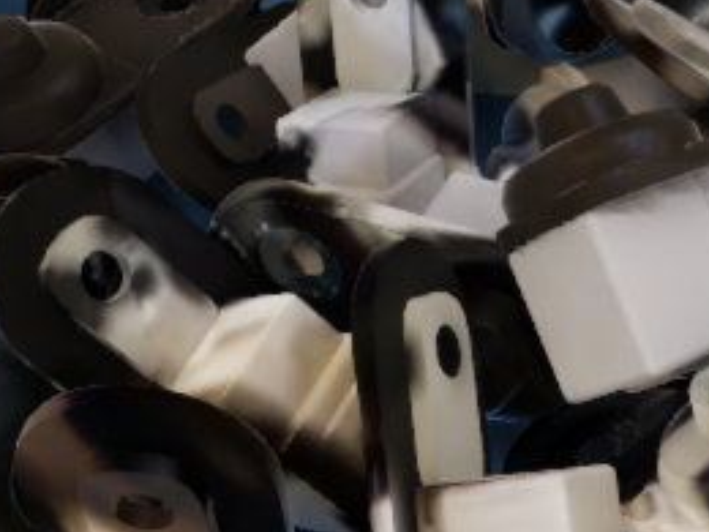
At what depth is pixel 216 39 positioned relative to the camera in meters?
0.207

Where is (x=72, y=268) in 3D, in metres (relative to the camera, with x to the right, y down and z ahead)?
(-0.031, 0.000, 0.159)

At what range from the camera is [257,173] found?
0.653ft

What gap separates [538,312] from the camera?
0.160 meters

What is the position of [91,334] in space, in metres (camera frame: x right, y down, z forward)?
(-0.030, 0.008, 0.162)

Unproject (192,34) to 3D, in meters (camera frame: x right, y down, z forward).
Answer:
(-0.023, -0.033, 0.206)

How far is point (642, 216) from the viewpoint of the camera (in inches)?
5.90

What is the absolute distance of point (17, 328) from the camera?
0.519 ft

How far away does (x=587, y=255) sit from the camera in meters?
0.149

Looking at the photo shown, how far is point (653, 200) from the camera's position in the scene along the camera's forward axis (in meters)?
0.151

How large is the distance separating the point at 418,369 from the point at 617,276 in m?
0.023

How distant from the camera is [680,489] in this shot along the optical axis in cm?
14.4

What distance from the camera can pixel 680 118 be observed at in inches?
6.05
